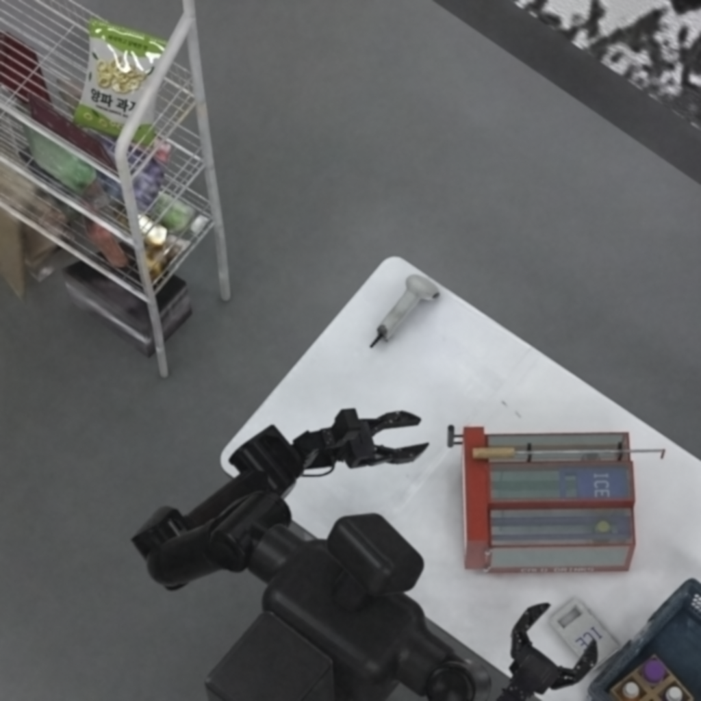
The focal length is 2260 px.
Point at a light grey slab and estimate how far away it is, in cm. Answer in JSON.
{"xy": [589, 629], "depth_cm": 444.8}
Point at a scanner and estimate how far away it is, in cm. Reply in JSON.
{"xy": [421, 291], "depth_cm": 469.4}
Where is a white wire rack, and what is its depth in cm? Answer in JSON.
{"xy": [165, 61], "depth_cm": 451.3}
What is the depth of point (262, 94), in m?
5.844
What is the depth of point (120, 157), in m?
4.576
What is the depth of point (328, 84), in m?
5.852
